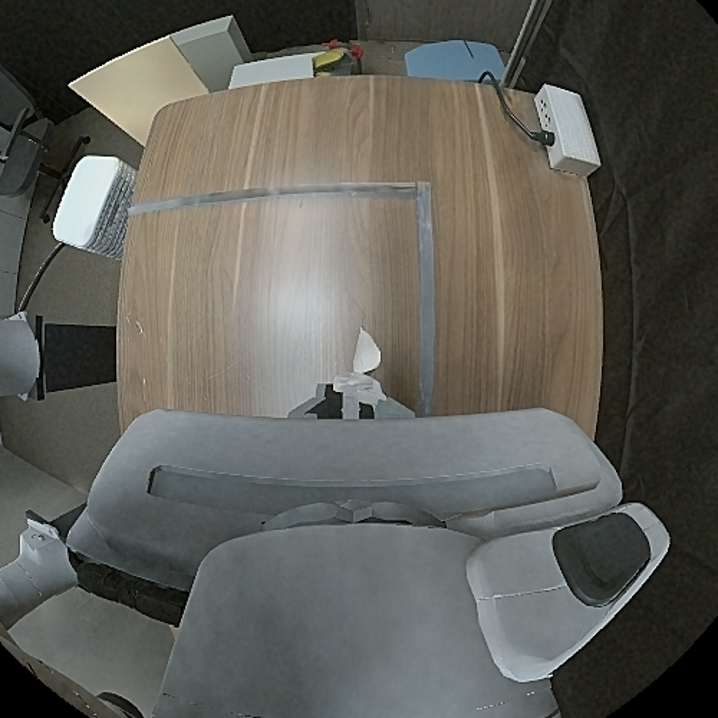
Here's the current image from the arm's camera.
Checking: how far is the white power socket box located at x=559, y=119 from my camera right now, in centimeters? 31.2 cm
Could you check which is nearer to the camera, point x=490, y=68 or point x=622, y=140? point x=622, y=140
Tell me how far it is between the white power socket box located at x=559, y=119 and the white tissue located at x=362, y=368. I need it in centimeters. 44.8 cm
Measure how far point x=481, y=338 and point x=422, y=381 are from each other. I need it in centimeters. 9.2 cm
